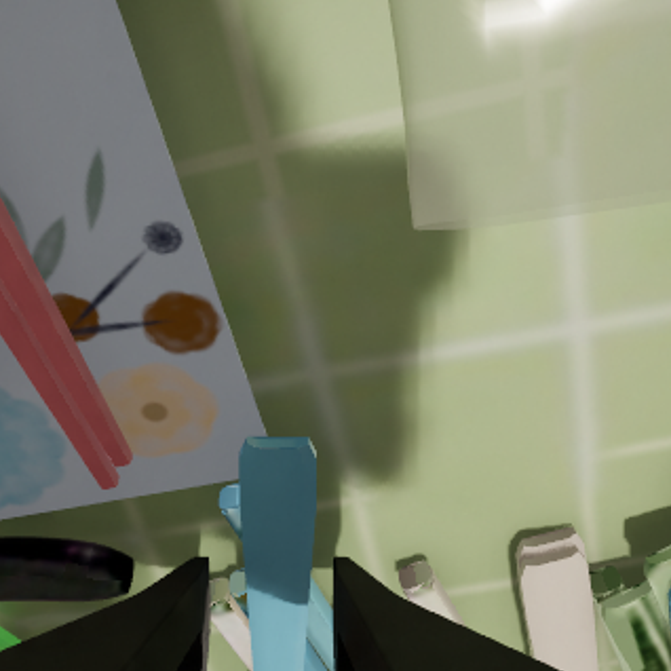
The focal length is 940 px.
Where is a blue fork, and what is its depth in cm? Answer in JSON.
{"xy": [285, 587], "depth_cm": 16.9}
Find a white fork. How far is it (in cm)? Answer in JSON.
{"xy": [545, 585], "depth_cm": 17.3}
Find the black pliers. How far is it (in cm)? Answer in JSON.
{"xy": [34, 570], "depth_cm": 15.9}
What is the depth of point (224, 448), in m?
0.158
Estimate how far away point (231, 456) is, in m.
0.159
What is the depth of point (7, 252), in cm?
13.0
